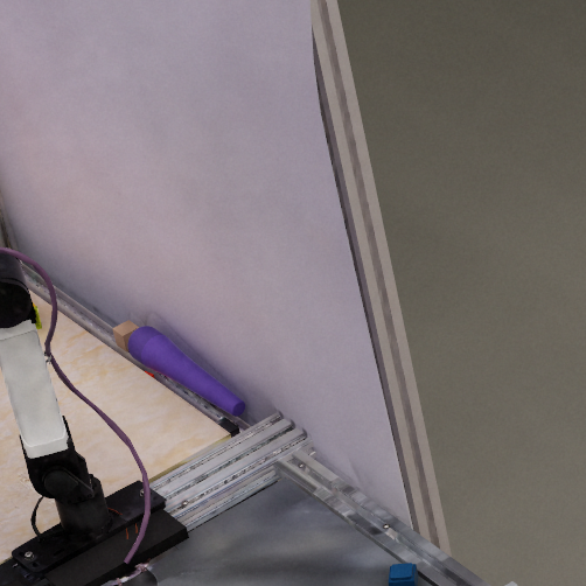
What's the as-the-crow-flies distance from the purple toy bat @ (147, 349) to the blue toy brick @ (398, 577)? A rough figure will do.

71 centimeters

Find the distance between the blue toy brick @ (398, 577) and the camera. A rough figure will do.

368 centimeters

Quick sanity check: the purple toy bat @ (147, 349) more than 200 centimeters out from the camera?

yes

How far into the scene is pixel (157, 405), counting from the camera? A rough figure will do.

412 centimeters

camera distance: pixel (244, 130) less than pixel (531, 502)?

yes

